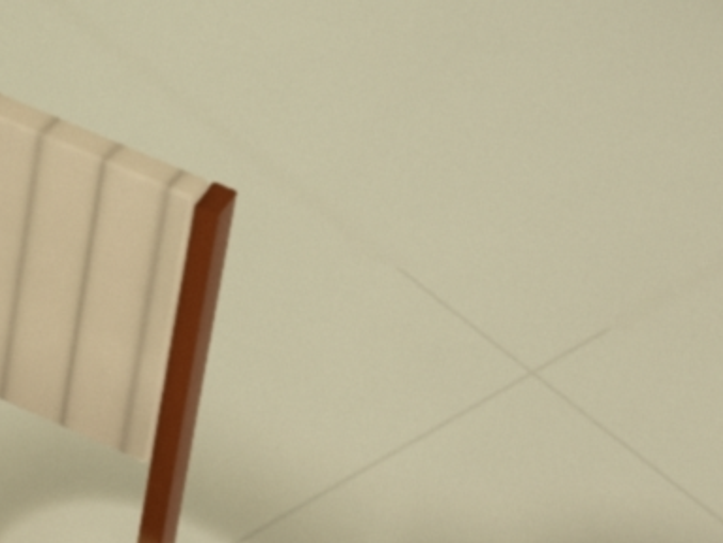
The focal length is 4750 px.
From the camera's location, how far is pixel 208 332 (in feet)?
14.17

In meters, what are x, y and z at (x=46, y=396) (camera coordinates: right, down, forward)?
(-0.293, 0.116, 4.406)

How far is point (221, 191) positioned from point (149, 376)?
208 mm

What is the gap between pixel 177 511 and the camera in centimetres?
445.9

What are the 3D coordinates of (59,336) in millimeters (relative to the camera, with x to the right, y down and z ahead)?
(-278, 60, 4358)

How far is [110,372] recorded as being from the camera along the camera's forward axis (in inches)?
171.44

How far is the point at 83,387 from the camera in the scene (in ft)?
14.37

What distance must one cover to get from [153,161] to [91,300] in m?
0.16

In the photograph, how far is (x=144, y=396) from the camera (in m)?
4.35

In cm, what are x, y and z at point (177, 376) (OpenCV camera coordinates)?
(-16.7, 9.5, 432.7)

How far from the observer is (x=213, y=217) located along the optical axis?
4209mm

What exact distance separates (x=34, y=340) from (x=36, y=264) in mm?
86

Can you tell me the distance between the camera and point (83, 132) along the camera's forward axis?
4.25 m

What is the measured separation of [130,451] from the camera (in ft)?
14.42

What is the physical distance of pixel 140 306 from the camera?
4296mm
